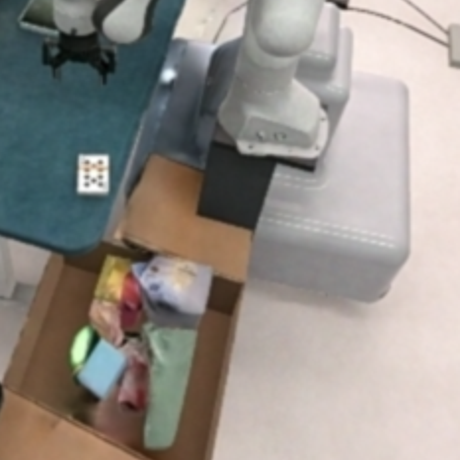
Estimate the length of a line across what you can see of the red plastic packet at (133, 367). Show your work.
True size ≈ 15.6 cm
Edges: (133, 340), (133, 416)
Size in pixels = 416 − 340 = 76 px
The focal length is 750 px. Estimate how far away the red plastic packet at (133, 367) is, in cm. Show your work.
Depth = focal length × true size ÷ size in pixels = 750 × 15.6 ÷ 76 = 153.9 cm
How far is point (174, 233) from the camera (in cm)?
174.3
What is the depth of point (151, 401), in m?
1.542
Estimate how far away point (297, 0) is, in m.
1.182
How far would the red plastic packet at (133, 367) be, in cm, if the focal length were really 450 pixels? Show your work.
Depth = focal length × true size ÷ size in pixels = 450 × 15.6 ÷ 76 = 92.4 cm
